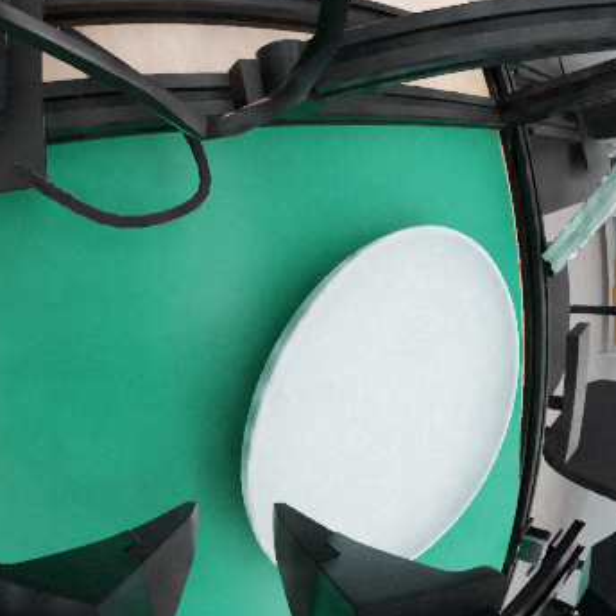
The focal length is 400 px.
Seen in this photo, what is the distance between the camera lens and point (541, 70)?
30.7cm

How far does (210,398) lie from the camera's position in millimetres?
163

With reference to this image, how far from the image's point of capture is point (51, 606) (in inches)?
1.64

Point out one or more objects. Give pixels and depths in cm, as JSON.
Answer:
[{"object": "white plate", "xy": [387, 378], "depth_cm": 21.1}]

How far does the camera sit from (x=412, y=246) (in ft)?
0.64

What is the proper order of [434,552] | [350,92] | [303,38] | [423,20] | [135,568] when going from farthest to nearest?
[434,552] → [303,38] → [350,92] → [423,20] → [135,568]

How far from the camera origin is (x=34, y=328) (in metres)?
0.12

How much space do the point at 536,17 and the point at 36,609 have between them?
8.04 inches

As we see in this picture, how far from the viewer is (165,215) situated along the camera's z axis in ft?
0.40

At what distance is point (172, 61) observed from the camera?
13.9cm

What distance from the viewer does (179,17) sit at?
0.13m

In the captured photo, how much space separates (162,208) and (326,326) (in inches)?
3.52

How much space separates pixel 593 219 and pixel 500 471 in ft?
0.73

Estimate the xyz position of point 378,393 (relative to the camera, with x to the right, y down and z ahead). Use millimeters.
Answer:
(38, 46, 208)

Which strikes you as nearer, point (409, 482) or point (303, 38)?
point (303, 38)

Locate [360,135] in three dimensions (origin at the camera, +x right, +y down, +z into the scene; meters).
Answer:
(0.030, -0.090, 0.195)

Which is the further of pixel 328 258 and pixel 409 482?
pixel 409 482

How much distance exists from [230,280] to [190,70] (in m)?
0.09
